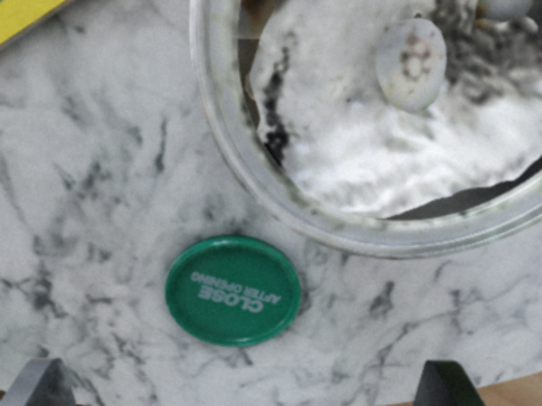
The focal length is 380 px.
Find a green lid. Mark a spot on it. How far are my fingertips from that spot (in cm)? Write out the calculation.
Where the fingertips would meet: pixel (246, 342), depth: about 10.4 cm
Green lid: pixel (234, 272), depth: about 23.6 cm
Ahead = object depth - fingertip depth = 23.6 - 10.4 = 13.2 cm
Right of the fingertips: about -1.0 cm
Down from the fingertips: about 0.1 cm
Total distance = sqrt(ahead^2 + right^2 + down^2) = sqrt(13.2^2 + (-1.0)^2 + 0.1^2) = 13.2 cm
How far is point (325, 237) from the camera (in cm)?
8.1
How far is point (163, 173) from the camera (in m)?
0.209
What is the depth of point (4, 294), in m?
0.251
